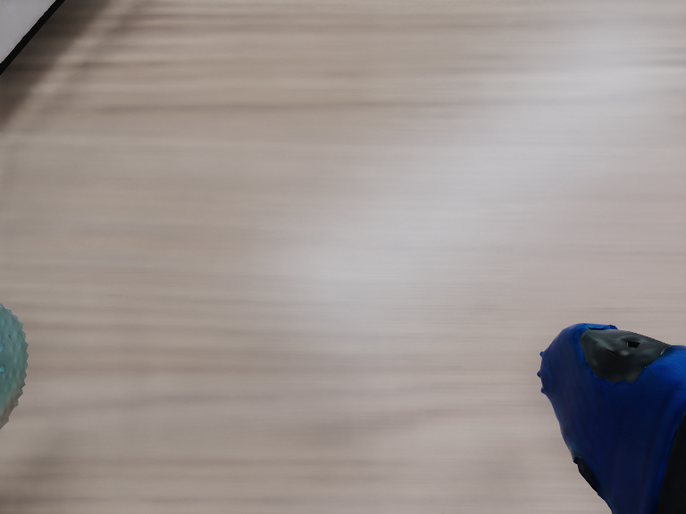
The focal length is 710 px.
<question>What depth does the camera see the surface at [204, 294] at? Give it in metres.</question>
<answer>The depth is 0.172 metres.</answer>
<question>Tell me which of the surface at [289, 3] and the surface at [204, 368] sits nearer to the lens.</question>
<answer>The surface at [204, 368] is nearer the lens.</answer>
<question>How far are the surface at [430, 333] and the surface at [204, 294] from each other? Give it in metres.</question>
<answer>0.055 metres</answer>
<question>From the surface at [112, 228], how far is the surface at [204, 368]? Give it in metres.</question>
<answer>That's roughly 0.043 metres.</answer>
<question>At what distance from the camera does the surface at [58, 461] appear? Give it in metres.</question>
<answer>0.161 metres or so.</answer>
<question>Tell me how far into the scene the surface at [430, 333] sits, measured from the camera. Give it in metres.</question>
<answer>Maybe 0.169 metres.</answer>
<question>The surface at [112, 228] — depth? Give it in metres.</question>
<answer>Roughly 0.177 metres.</answer>
